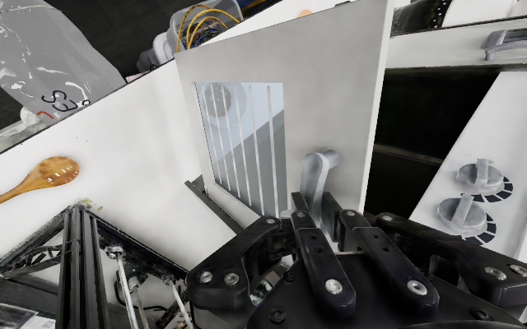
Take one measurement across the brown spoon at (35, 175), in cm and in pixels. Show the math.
Real size ≈ 3.9 cm
Edge pixels: (33, 166), (40, 189)
Size in the image = √((40 - 33)² + (189 - 166)²) = 24 px
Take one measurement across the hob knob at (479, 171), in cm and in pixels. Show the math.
Real size ≈ 4.5 cm
Edge pixels: (479, 158), (479, 192)
Size in the image = 192 - 158 = 34 px
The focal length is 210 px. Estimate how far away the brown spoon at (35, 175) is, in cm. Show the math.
Distance = focal length · real size / size in the image = 210 · 3.9 / 24 = 34.1 cm
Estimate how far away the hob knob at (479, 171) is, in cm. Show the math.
Distance = focal length · real size / size in the image = 210 · 4.5 / 34 = 27.8 cm
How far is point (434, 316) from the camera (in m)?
0.063
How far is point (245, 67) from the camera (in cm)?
21.1
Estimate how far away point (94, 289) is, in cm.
24.0
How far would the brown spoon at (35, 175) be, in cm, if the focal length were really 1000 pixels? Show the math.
Distance = focal length · real size / size in the image = 1000 · 3.9 / 24 = 162.5 cm
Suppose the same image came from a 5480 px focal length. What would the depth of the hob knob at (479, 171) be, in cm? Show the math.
Distance = focal length · real size / size in the image = 5480 · 4.5 / 34 = 725.3 cm
